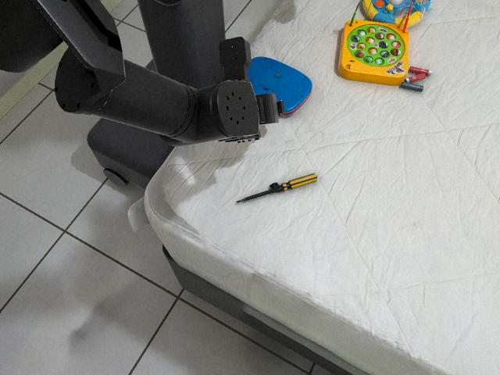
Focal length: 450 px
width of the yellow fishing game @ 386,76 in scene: 16.0 centimeters
